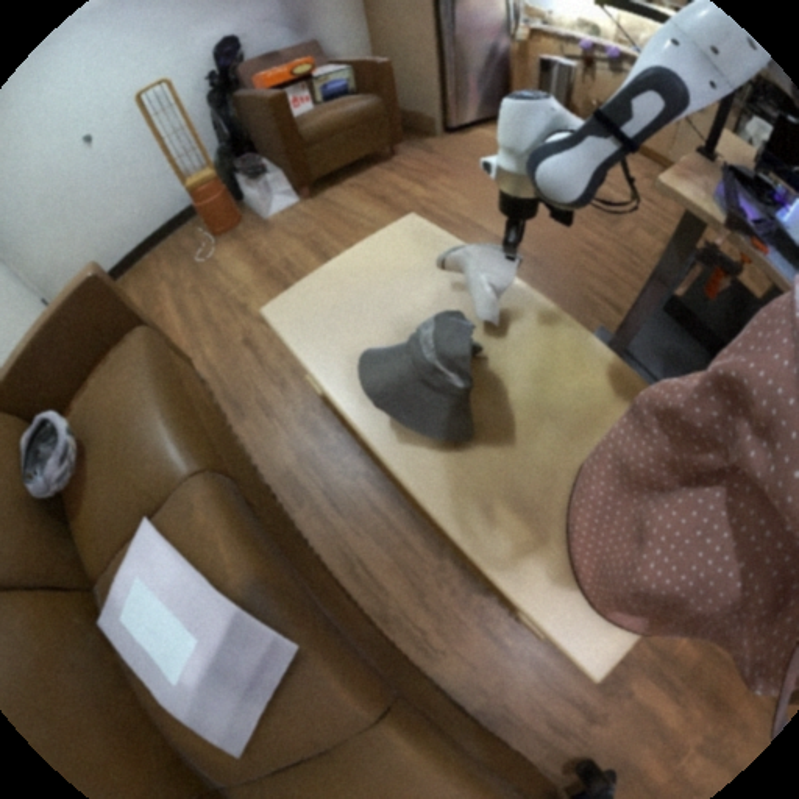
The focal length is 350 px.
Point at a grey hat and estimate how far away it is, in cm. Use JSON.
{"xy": [440, 404], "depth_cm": 53.9}
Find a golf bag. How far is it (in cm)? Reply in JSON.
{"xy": [220, 122], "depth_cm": 140.2}
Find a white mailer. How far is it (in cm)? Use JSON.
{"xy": [217, 649], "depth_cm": 43.3}
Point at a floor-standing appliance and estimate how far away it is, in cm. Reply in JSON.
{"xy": [216, 206], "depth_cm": 154.8}
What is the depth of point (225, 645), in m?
0.437
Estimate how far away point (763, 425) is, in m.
0.146
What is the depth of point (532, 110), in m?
0.338
